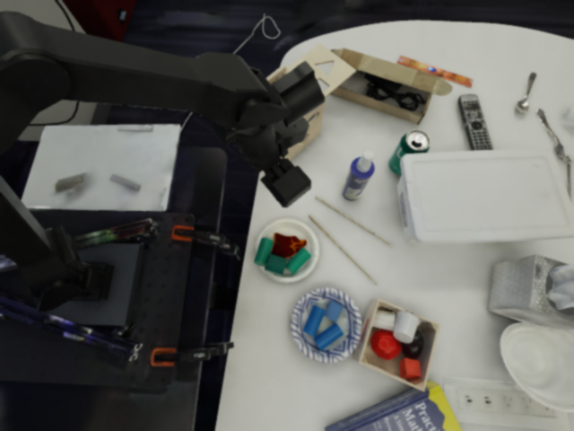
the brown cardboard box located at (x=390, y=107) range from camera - 80.6 centimeters
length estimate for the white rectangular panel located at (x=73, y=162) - 30.3 centimeters
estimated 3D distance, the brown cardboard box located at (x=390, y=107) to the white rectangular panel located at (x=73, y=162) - 76.7 centimeters
